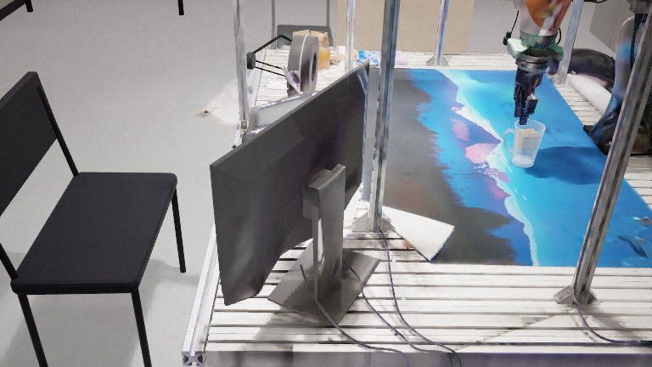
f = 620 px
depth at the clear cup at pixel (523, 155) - 1.91 m.
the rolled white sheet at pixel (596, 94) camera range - 2.33 m.
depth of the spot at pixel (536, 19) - 1.67 m.
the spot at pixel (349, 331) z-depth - 1.32 m.
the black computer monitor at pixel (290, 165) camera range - 1.20 m.
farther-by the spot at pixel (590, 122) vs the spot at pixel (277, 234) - 1.00 m.
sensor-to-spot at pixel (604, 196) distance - 1.26 m.
